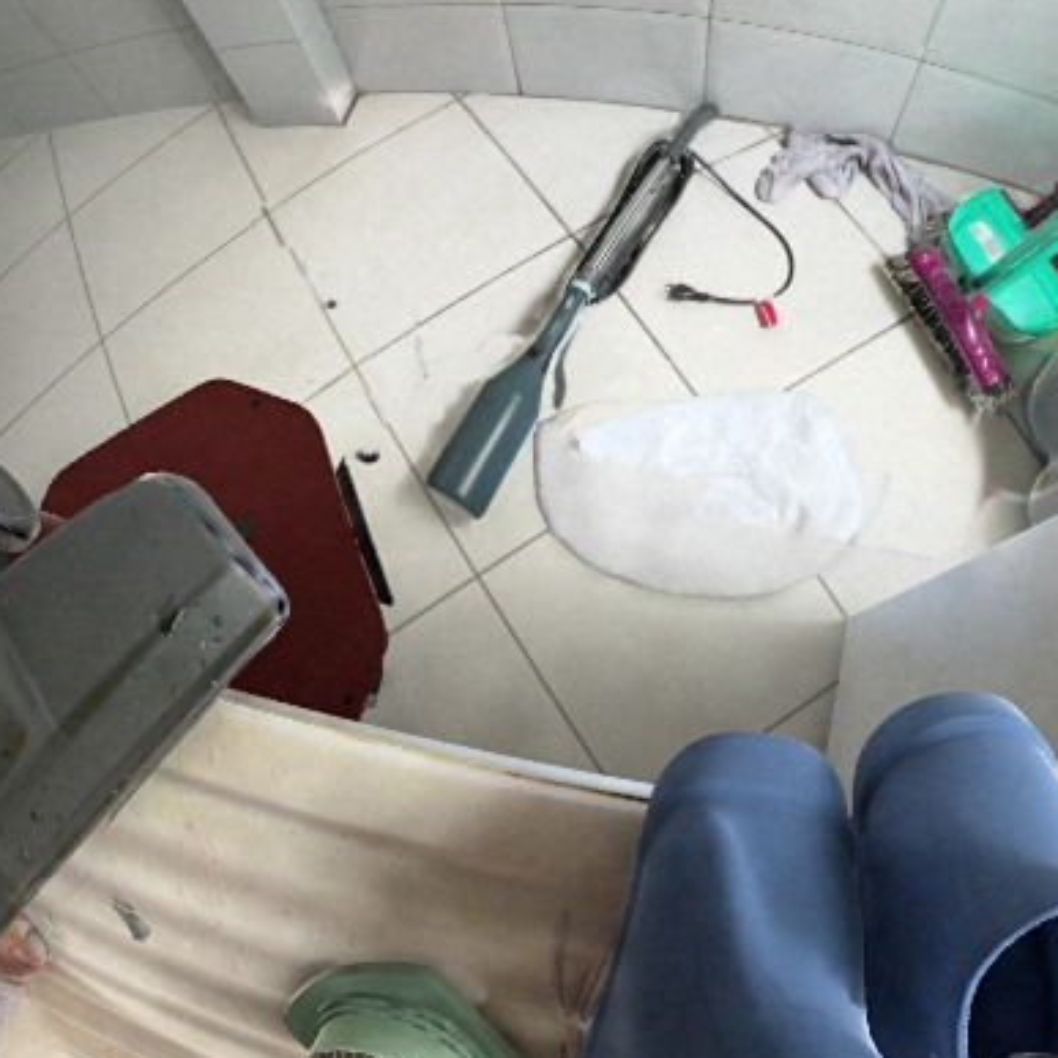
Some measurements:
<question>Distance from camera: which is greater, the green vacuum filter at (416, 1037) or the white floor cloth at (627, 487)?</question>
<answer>white floor cloth</answer>
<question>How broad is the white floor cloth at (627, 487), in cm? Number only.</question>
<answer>30.2</answer>
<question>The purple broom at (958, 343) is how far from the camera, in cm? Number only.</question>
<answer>108.9</answer>
